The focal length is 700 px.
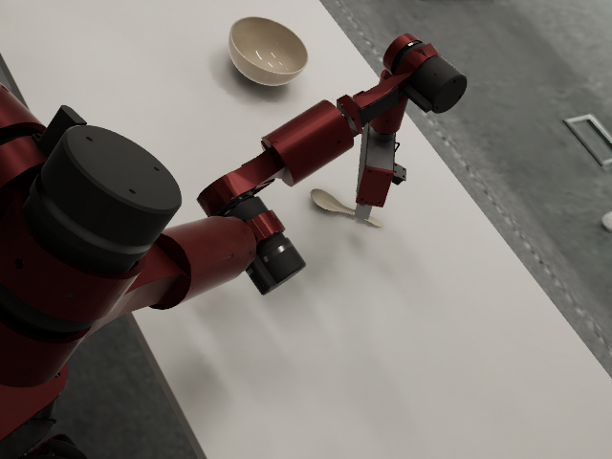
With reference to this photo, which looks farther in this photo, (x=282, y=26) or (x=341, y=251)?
(x=282, y=26)

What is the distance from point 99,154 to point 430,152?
101.8cm

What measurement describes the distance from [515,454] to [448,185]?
0.52 meters

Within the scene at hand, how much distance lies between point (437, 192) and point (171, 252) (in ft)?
2.52

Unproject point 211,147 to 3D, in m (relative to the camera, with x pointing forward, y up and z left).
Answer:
(1.152, 0.135, 0.155)

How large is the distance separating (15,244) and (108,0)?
96.2 cm

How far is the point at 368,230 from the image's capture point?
1180mm

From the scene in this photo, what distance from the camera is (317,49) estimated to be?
142.9 centimetres

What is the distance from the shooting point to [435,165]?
135.3cm

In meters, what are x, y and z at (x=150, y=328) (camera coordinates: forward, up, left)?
(0.919, -0.130, 0.204)

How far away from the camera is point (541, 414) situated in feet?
3.58

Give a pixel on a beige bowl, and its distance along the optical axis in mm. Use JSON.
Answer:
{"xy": [260, 38], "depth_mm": 1329}

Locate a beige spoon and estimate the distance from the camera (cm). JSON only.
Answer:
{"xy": [326, 197], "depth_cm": 117.7}

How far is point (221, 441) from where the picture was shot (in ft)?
2.84

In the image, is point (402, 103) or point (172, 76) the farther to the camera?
point (172, 76)

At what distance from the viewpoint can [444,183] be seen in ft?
4.37

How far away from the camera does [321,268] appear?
109.2cm

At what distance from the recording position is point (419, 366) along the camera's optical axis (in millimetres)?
1053

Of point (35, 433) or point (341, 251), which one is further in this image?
point (35, 433)
